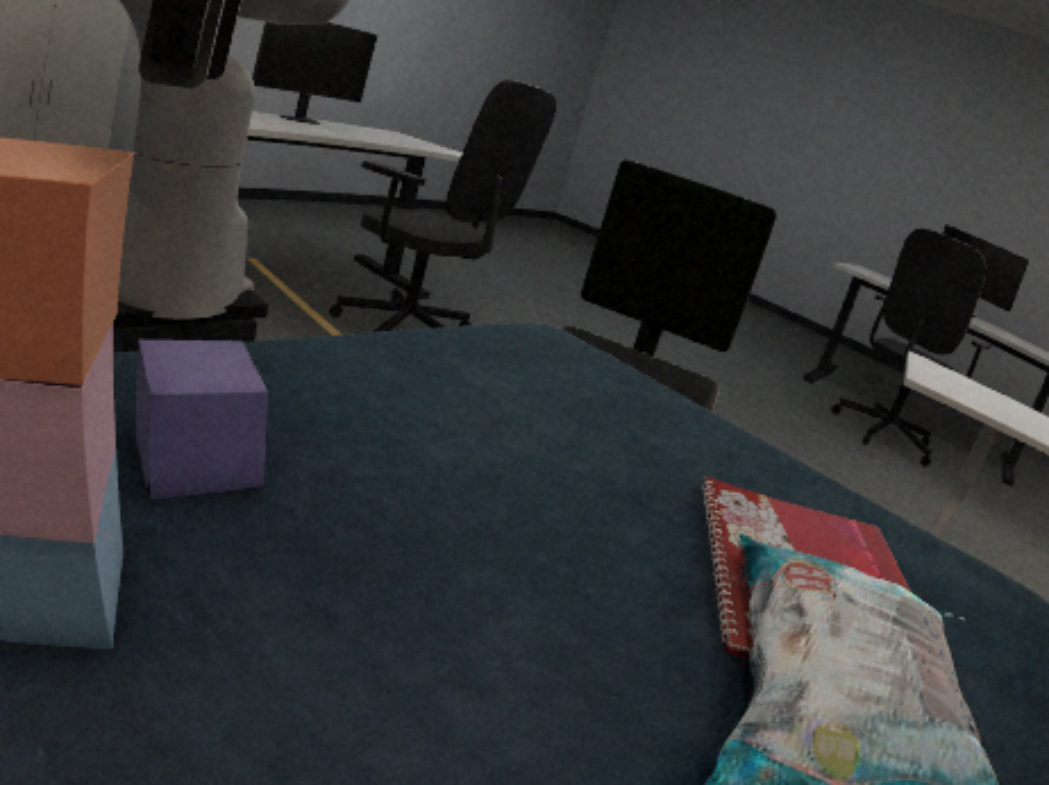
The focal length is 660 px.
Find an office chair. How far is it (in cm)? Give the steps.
Position in the image: (661, 250)
Opposite edges: (592, 256), (744, 310)
Apparent size = √((744 − 592)² + (310 − 256)²) = 161 px
Physical size ≈ 42.5 cm
Depth = focal length × physical size ÷ apparent size = 660 × 42.5 ÷ 161 = 174.2 cm
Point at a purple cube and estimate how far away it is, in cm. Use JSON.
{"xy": [210, 411], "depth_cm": 33.8}
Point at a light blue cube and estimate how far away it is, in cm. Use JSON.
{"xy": [53, 602], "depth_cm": 21.0}
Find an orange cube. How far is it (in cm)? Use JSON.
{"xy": [28, 250], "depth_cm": 16.0}
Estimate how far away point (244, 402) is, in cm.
35.0
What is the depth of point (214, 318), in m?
0.585
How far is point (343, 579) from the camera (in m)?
0.331
